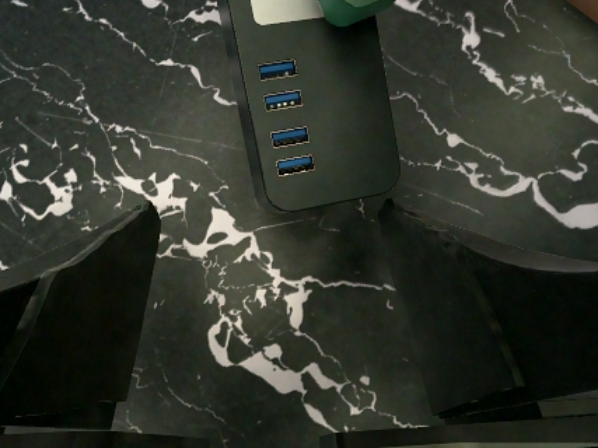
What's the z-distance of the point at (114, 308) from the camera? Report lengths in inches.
4.1
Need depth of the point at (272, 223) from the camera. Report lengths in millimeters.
178
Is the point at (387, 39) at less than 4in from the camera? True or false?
false
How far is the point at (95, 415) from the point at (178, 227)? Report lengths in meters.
0.093
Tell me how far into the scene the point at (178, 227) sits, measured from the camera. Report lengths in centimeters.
17.7
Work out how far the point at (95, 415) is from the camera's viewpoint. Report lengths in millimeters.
100
